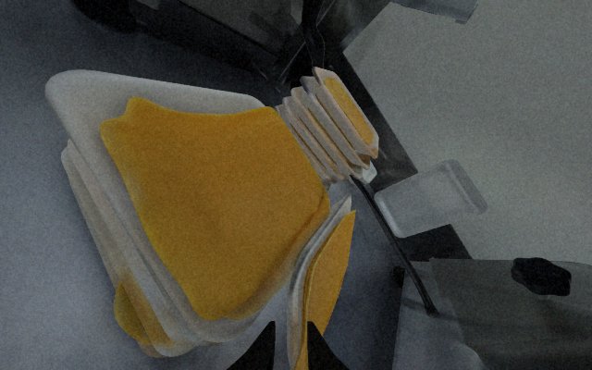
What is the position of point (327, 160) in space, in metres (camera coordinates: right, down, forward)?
(0.039, -0.030, 0.211)

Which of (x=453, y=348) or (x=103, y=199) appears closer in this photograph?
(x=103, y=199)

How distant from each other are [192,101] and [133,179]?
0.230 feet

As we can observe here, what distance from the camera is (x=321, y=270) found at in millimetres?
156

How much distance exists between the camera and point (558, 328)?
16.7 centimetres

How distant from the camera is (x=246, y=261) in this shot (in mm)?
86

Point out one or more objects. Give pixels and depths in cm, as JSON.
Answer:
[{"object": "white tray", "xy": [441, 184], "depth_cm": 43.4}, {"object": "cheese tray", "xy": [327, 265], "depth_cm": 17.6}]

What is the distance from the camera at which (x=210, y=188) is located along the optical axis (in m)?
0.094

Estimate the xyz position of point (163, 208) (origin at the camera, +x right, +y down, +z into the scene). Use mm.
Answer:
(-52, 9, 68)

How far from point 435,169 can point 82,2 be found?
2.011 feet

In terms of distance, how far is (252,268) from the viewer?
8.5cm

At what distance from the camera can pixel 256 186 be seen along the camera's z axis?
11.9 cm

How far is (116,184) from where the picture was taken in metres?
0.064

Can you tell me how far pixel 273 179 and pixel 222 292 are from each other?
80 mm

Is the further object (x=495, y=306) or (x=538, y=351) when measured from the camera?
(x=495, y=306)

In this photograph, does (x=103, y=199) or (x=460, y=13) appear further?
(x=460, y=13)

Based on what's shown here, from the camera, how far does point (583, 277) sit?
0.652 feet

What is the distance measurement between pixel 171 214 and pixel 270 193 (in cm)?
6.3
